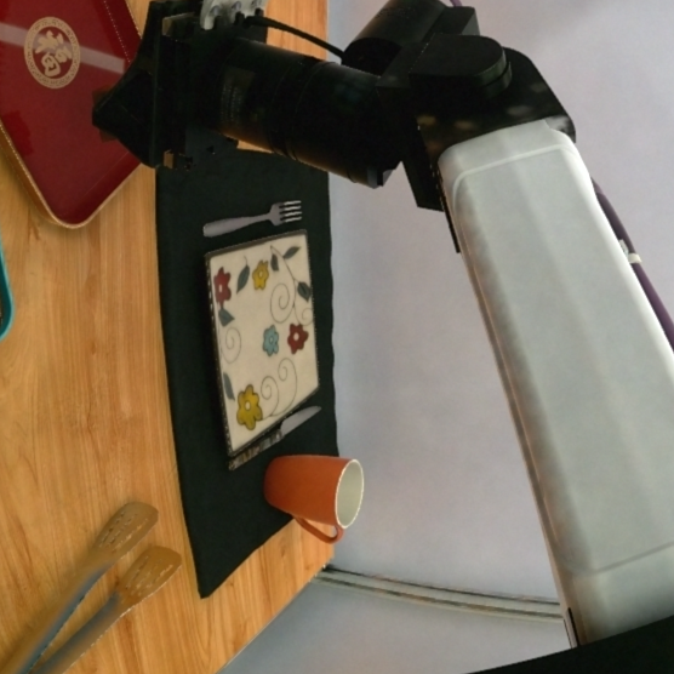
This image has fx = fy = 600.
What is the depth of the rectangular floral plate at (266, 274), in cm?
68.6
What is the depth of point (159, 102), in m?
0.31
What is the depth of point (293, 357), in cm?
73.6
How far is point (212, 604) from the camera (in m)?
0.58
